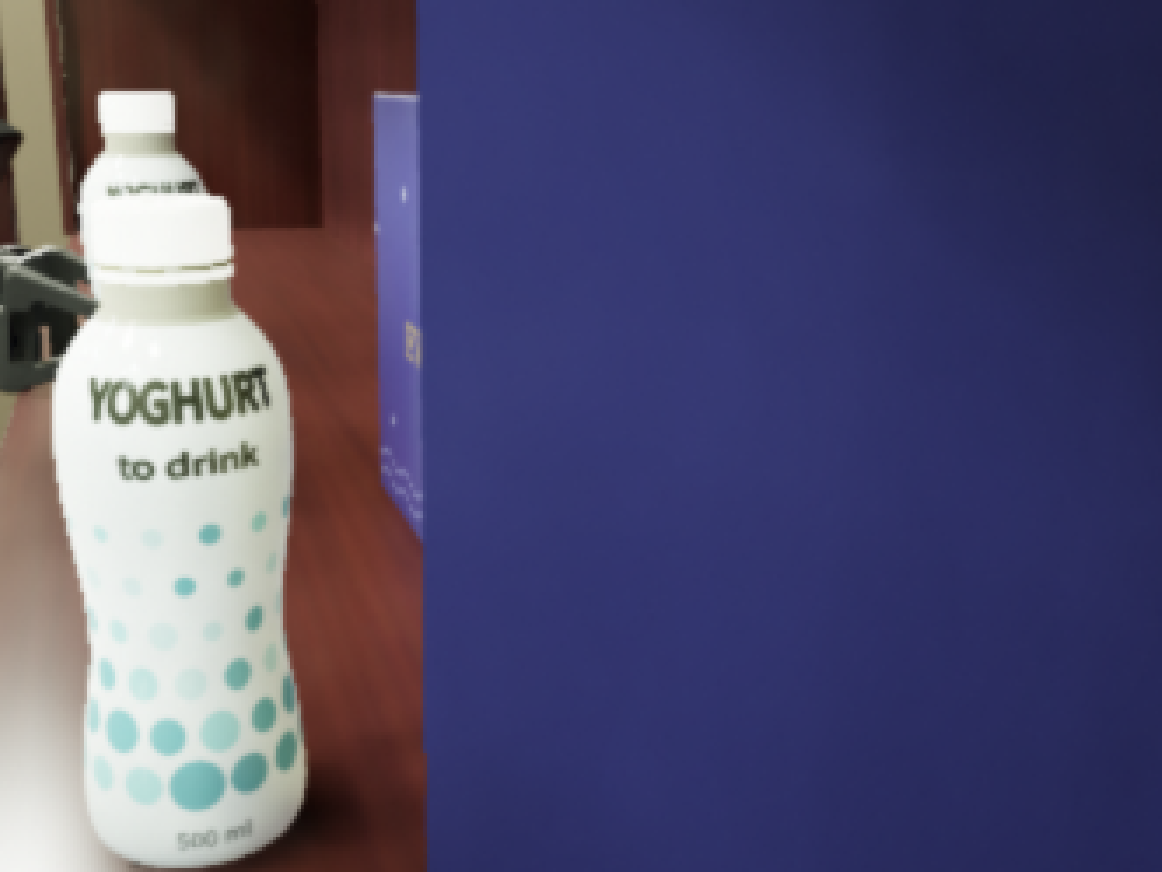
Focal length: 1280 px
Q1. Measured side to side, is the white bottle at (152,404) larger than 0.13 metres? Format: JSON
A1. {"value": false}

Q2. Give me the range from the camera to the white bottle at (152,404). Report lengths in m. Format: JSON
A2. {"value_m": 0.36}

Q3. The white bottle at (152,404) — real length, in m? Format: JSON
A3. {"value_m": 0.18}

